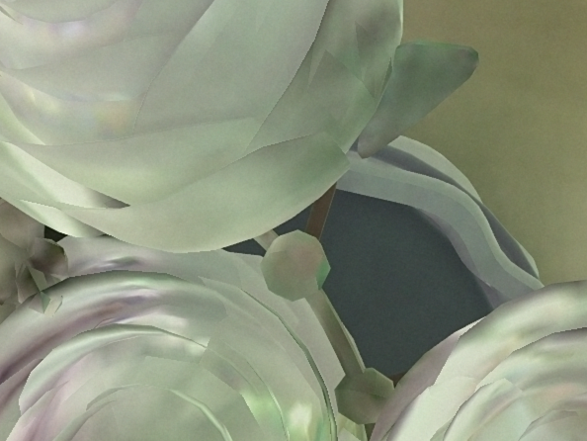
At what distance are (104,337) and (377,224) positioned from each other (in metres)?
0.072

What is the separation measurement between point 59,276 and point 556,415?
0.134ft

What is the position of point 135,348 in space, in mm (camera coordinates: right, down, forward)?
(-13, 11, 80)

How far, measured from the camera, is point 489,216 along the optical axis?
0.143 meters

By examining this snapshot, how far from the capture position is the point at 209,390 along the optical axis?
0.257ft

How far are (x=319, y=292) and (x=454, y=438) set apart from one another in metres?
0.017

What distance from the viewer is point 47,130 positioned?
6.6 cm

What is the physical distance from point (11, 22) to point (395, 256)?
9.1cm

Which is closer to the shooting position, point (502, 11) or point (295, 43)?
point (295, 43)

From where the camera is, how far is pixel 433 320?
0.146 m

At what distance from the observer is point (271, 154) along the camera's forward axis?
0.057 m

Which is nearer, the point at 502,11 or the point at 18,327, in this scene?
the point at 18,327

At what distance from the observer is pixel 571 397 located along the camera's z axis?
61mm

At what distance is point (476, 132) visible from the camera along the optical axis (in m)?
0.249

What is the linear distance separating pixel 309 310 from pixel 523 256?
0.213ft

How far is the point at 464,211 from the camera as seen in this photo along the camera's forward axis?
13.4 cm

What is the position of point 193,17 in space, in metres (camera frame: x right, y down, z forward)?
(-0.006, -0.012, 0.059)

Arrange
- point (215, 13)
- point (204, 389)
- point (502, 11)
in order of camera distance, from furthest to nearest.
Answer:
point (502, 11) → point (204, 389) → point (215, 13)

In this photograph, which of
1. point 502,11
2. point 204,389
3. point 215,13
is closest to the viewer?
point 215,13

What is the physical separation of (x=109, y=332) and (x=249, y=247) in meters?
0.068

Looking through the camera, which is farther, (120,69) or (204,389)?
(204,389)

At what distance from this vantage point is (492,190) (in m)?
0.252

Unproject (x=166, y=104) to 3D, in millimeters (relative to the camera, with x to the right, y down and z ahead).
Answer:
(-7, -7, 57)
